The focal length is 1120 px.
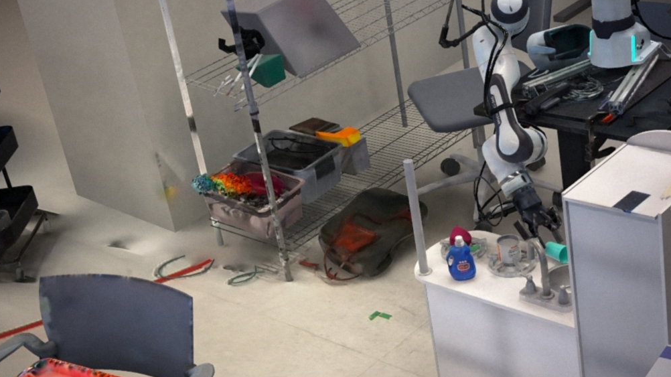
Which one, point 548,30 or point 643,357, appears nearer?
point 643,357

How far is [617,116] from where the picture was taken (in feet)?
10.201

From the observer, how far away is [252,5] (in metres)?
4.010

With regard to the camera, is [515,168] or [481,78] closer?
[515,168]

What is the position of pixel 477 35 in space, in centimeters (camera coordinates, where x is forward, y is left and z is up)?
(317.8, -40.3, 43.6)

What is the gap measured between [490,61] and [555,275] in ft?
2.009

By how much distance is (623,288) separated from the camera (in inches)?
104.17

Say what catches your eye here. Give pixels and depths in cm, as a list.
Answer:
- backpack (362,225): 415.0 cm
- tap spout (530,246): 292.3 cm
- blue detergent bottle (465,261): 305.1 cm
- coiled gray cable (599,87): 325.7 cm

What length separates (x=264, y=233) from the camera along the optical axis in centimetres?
410.6

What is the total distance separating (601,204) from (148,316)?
1094mm

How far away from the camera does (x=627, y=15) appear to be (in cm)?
323.2

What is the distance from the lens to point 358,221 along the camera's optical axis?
415.7cm

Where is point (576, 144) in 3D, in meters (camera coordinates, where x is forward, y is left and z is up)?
(3.236, -0.697, 0.126)

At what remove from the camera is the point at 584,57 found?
3.568 m

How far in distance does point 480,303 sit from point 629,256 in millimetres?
533

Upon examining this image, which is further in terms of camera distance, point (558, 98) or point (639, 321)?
point (558, 98)

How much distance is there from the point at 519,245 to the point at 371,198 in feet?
3.979

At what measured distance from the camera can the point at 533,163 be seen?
456.0 centimetres
